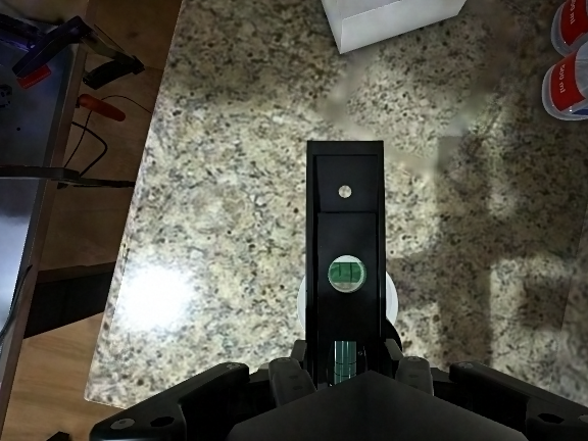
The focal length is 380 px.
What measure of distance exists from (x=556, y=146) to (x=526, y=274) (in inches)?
5.58

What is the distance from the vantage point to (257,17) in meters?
0.414

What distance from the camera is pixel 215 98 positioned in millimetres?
415

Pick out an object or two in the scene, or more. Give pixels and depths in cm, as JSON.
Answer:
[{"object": "black spirit level", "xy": [327, 301], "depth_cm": 18.5}]

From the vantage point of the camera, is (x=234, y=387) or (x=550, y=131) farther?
(x=550, y=131)

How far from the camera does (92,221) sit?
4.327 ft

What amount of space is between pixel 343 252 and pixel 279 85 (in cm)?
27.9

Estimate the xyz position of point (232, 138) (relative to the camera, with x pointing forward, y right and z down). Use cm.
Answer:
(41.2, -6.4, -8.8)

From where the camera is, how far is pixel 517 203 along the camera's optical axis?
384 millimetres

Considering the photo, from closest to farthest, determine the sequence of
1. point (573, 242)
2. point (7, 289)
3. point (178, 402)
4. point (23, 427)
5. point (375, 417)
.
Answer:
1. point (375, 417)
2. point (178, 402)
3. point (573, 242)
4. point (7, 289)
5. point (23, 427)

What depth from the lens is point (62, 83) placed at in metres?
0.468

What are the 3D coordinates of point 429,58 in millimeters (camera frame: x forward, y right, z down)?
(397, 147, -175)

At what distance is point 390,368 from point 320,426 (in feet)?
0.393

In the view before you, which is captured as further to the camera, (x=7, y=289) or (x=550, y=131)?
(x=7, y=289)

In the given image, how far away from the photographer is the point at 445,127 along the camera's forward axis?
1.289 feet

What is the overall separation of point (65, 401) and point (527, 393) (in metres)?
1.537

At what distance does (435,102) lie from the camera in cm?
39.5

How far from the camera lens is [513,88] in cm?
38.8
